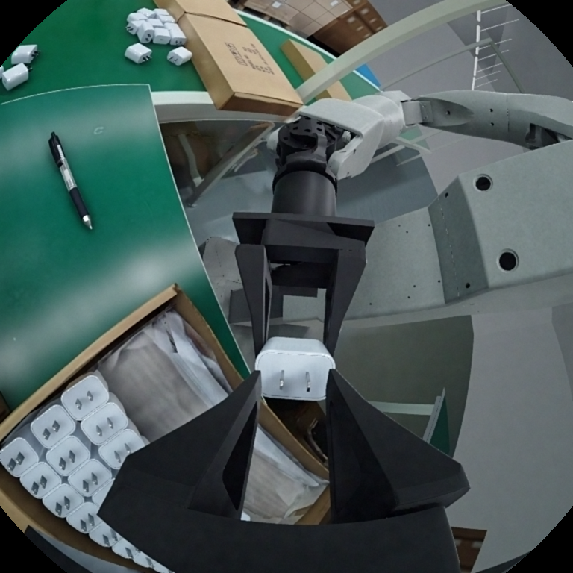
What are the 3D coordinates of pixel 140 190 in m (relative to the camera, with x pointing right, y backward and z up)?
(-0.172, -0.243, 0.113)

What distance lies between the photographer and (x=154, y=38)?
309 mm

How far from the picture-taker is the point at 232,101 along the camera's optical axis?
0.41 m

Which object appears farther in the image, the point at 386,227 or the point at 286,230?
the point at 386,227

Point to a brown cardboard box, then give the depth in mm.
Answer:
(233,68), 390 mm

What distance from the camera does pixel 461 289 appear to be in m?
0.29

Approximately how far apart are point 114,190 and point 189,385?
0.24m

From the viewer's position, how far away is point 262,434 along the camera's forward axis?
260 mm

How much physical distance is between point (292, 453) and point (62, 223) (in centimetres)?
38.9

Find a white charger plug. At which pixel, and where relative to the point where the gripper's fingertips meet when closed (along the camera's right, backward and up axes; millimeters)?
[77,399], offset (-167, -22, -45)

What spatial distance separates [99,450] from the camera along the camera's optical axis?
13.2 centimetres

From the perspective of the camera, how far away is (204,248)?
2.767 feet

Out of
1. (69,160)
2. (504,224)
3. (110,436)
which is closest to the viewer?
(110,436)

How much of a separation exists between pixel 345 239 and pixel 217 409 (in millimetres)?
135

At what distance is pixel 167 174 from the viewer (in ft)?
0.88

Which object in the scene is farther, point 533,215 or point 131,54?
point 131,54

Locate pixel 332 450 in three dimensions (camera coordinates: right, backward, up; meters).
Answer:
(0.018, -0.082, -0.064)

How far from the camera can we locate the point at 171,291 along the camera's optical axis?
193 millimetres

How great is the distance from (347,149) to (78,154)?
1.014ft
